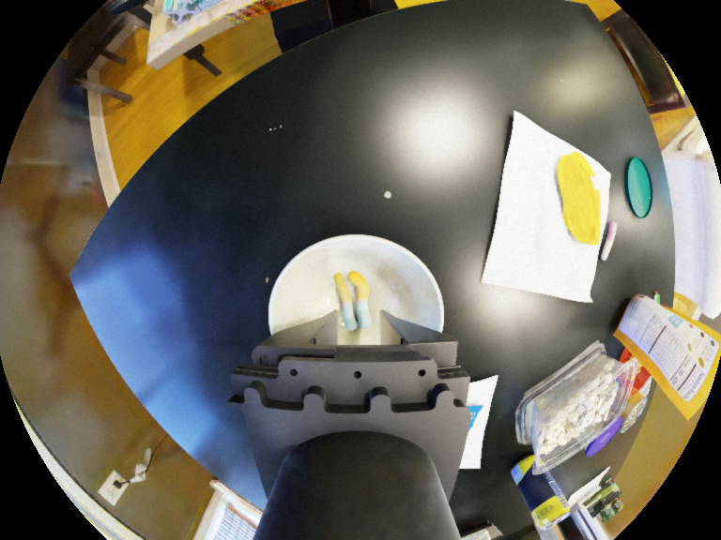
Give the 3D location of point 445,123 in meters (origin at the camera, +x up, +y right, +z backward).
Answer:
(0.127, 0.073, -0.187)

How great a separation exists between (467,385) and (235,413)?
299mm

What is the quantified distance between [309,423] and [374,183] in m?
0.18

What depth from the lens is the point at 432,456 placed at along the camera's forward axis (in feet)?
0.22

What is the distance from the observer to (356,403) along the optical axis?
74 millimetres

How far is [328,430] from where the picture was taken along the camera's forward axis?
6.8 centimetres

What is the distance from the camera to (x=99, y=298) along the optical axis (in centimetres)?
22.3

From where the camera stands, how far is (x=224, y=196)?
0.656 feet

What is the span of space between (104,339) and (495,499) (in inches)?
30.53

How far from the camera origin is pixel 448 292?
22.1 centimetres

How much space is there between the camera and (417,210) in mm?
204

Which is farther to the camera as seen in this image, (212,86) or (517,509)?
(212,86)

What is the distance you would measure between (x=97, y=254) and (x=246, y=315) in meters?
0.25

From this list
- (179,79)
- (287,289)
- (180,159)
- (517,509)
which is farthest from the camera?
(179,79)

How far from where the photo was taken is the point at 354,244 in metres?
0.17

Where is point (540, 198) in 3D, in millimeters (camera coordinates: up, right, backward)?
(70, 175, -199)
